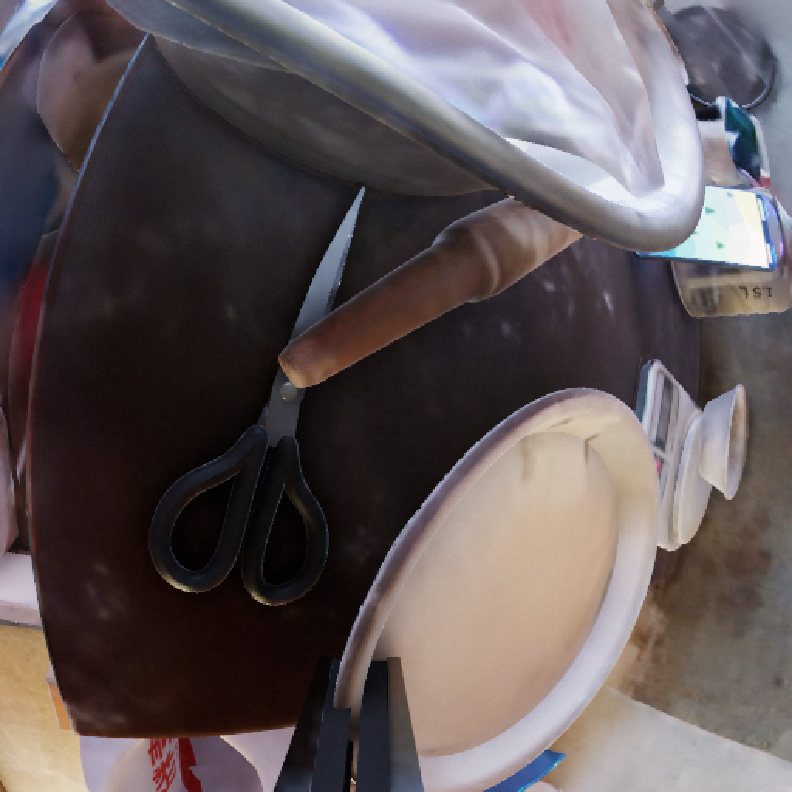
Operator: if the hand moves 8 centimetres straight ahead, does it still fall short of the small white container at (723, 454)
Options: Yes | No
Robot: Yes
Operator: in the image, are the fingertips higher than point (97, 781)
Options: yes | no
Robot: yes
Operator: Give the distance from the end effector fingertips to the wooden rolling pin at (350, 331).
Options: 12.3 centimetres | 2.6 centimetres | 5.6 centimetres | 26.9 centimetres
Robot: 12.3 centimetres
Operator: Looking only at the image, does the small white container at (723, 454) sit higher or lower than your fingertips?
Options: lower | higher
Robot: higher
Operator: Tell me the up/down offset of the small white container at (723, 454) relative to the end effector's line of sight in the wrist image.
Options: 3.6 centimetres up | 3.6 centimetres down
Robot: 3.6 centimetres up
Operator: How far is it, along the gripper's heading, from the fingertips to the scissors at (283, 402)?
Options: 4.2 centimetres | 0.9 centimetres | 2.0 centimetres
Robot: 4.2 centimetres
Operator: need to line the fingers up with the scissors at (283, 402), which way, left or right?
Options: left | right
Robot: left
